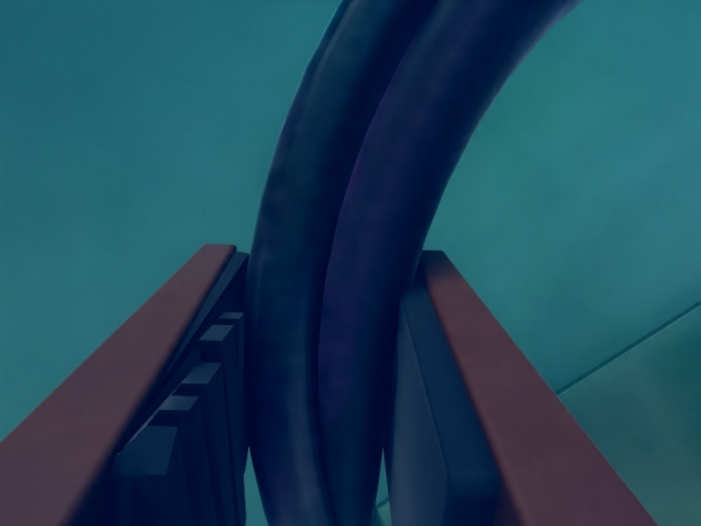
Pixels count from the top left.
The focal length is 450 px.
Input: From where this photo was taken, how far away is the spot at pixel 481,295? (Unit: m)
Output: 0.133 m.
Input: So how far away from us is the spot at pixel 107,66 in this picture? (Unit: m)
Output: 0.119 m.
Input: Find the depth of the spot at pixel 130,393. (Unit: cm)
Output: 3.1 cm.
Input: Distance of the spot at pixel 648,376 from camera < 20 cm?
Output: Yes.
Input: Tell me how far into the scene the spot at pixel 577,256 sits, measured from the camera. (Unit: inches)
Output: 5.3 in.
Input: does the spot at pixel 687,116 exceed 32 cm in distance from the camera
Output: No.
